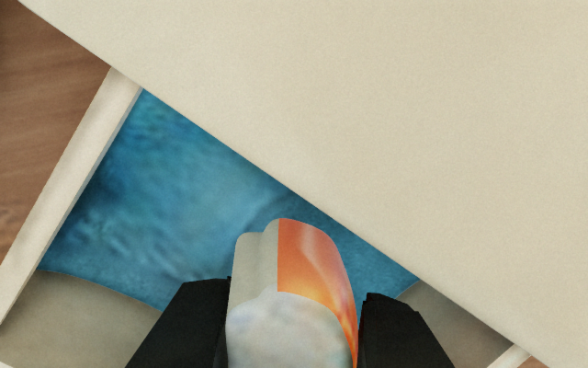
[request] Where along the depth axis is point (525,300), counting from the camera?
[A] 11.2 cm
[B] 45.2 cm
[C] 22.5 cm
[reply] A
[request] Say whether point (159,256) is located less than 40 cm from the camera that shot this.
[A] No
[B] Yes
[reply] B
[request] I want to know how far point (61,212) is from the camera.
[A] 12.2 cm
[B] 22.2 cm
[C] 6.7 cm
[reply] A
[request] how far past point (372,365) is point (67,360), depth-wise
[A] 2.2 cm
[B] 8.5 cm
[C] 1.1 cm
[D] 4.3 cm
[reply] D
